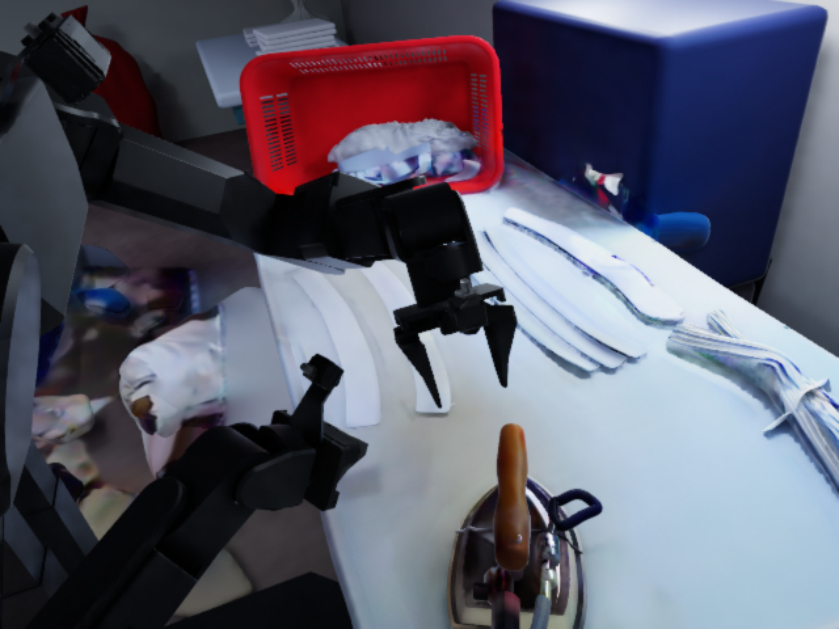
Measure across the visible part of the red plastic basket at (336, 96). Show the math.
Real span ~ 58.2 cm
Edge pixels: (247, 134), (501, 111)
Span in the image = sqrt((501 - 247)**2 + (134 - 111)**2) = 255 px
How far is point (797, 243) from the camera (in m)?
1.38
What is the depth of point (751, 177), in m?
1.26
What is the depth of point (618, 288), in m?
1.04
